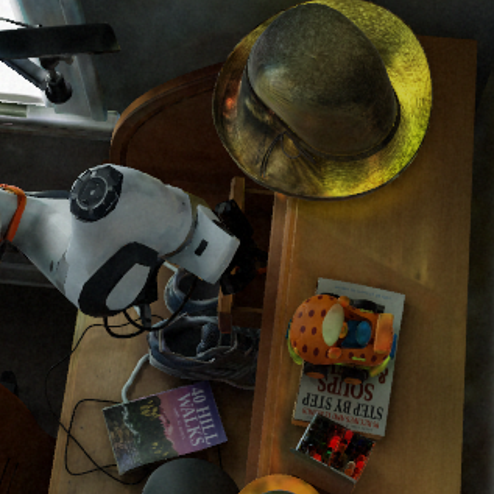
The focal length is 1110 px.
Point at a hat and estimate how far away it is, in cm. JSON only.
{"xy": [321, 81], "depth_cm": 131.1}
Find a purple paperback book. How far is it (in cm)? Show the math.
Position in the image: (159, 429)
Endpoints: (110, 442), (217, 410)
Size in the image = sqrt((217 - 110)**2 + (442 - 410)**2) = 112 px
Physical size ~ 16.8 cm
Distance from the camera = focal length * physical size / size in the image = 1110 * 16.8 / 112 = 166.5 cm
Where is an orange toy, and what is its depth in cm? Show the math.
Position in the image: (323, 343)
Endpoints: (286, 329), (395, 347)
Size in the image = sqrt((395 - 286)**2 + (347 - 329)**2) = 110 px
Physical size ~ 12.7 cm
Distance from the camera = focal length * physical size / size in the image = 1110 * 12.7 / 110 = 128.2 cm
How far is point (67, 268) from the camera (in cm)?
128.1
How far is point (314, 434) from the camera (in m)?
1.190
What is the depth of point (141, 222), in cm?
125.5
